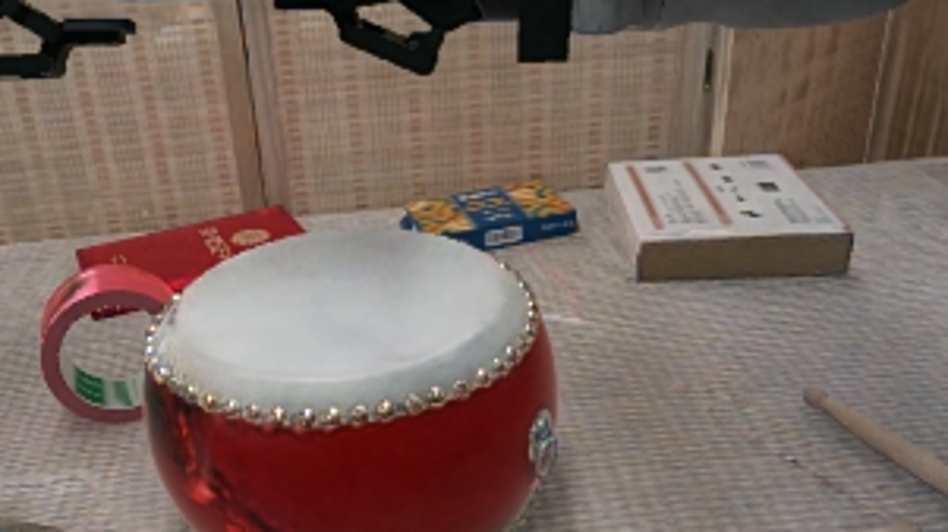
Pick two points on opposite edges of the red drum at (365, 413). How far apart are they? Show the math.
Actual span: about 21.9 cm
Edge pixels: (144, 413), (557, 413)
Span in pixels = 557 - 144 = 413 px
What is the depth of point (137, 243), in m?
0.926
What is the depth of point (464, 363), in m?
0.451
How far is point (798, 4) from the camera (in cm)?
45.7
